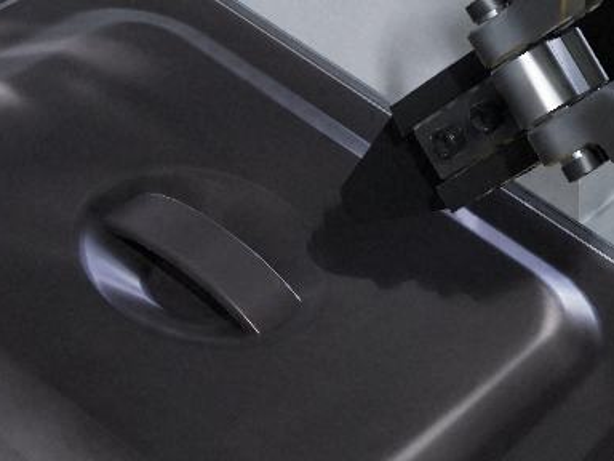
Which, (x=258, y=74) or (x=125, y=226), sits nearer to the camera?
(x=125, y=226)

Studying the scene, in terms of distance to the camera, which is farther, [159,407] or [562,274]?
[562,274]

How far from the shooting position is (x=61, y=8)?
0.49 metres

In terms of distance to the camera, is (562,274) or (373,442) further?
(562,274)

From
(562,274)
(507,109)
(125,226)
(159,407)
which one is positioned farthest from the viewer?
(562,274)

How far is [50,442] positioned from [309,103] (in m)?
0.13

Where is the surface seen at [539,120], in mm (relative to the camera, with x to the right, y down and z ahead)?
(34, -16, 321)

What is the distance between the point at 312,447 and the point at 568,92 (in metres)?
0.11

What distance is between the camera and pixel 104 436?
392 mm

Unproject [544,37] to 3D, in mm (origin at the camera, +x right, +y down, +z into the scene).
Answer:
(36, -29, 332)

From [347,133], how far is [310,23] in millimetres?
107

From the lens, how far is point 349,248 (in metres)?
0.45

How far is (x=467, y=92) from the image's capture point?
345mm

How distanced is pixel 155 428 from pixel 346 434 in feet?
0.12

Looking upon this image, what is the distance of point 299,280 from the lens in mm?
441

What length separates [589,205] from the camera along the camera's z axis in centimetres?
107.2

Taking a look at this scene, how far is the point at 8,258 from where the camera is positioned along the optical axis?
421 mm

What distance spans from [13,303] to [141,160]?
54 millimetres

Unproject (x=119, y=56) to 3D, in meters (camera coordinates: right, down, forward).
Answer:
(-0.041, -0.038, 0.477)

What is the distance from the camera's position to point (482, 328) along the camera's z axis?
0.44 m

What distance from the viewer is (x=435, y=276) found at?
448 millimetres

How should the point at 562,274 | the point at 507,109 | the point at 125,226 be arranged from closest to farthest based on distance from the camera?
the point at 507,109
the point at 125,226
the point at 562,274
